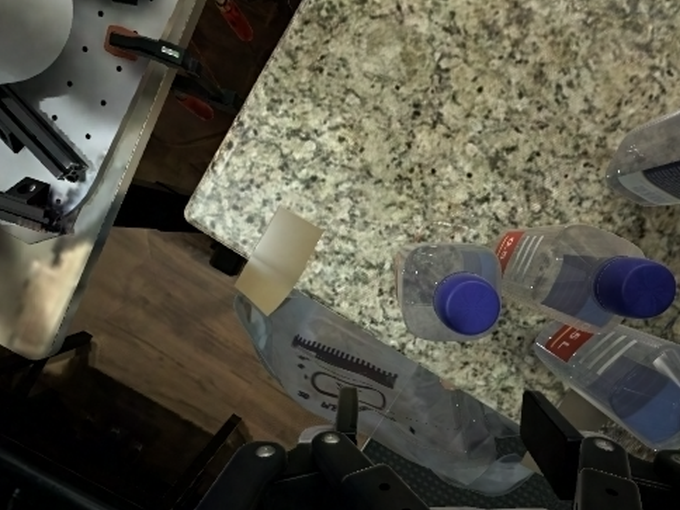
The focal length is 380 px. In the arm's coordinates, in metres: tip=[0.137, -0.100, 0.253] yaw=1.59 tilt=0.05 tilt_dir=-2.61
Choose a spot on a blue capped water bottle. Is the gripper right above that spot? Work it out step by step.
Blue capped water bottle: pixel (659, 391)
Where the gripper would land: (405, 314)
Gap right in the image ≈ 0.142 m
Gap up in the image ≈ -0.014 m
Image right, in the arm's axes = (cos(yaw), sin(yaw)) = (cos(1.59), sin(1.59)) = (-0.019, 1.000)
Image up, in the arm's axes = (-sin(yaw), cos(yaw)) = (-1.000, -0.019)
Move = gap right × image right + gap up × image up = 0.142 × (-0.019, 1.000) + (-0.014) × (-1.000, -0.019) = (0.011, 0.142) m
New position = tip + move = (0.137, -0.100) + (0.011, 0.142) = (0.148, 0.042) m
Distance to move = √(0.011² + 0.142²) = 0.142 m
Lined up (within 0.02 m)? 0.142 ≥ 0.02, so no
